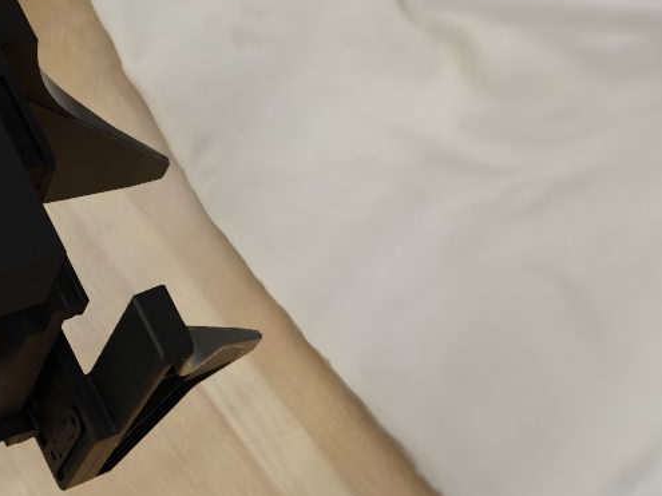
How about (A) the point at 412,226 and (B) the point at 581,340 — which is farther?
(A) the point at 412,226

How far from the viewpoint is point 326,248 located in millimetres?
572

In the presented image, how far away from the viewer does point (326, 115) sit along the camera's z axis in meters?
0.587

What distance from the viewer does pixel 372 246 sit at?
0.567 metres

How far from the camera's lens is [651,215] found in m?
0.520

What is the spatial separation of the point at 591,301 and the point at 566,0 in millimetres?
165

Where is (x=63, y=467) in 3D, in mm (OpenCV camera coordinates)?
(-84, 70, 391)

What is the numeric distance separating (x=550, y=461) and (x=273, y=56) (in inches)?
9.33

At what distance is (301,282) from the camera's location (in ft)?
1.876

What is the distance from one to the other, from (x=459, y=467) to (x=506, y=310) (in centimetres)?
7.4

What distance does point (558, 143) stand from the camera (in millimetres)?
550

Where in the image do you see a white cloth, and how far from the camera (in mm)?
[573, 191], 536 mm

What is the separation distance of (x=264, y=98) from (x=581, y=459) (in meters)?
0.231

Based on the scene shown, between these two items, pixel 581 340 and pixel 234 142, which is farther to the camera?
pixel 234 142

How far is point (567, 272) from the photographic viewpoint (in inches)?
20.77

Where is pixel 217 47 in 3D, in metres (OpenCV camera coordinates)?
(-0.055, -0.099, 0.599)

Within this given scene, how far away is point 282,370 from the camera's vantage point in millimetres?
579
